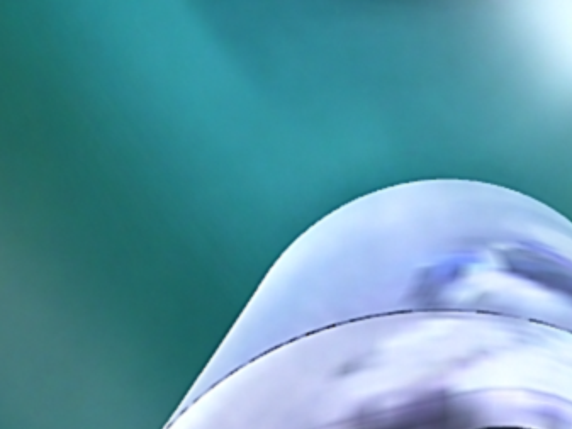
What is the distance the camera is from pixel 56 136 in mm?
214

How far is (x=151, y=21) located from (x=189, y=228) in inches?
1.97

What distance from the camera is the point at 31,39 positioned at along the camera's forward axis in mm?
210

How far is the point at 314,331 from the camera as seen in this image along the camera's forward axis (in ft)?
0.315

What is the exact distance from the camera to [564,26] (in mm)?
191

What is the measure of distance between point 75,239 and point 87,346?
0.027 metres

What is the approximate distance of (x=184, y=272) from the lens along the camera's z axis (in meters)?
0.216

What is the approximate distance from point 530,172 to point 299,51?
62 mm

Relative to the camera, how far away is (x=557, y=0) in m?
0.190

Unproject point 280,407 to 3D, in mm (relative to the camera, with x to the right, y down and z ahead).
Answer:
(0, 17, 75)

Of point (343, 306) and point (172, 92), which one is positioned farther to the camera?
point (172, 92)

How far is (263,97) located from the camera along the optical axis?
0.205 m

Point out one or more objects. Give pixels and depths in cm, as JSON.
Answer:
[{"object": "white housing", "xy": [469, 261], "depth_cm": 10.3}]

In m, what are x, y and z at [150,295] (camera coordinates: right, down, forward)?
(-0.033, 0.020, 0.218)

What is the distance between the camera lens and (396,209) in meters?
0.151

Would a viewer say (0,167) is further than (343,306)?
Yes
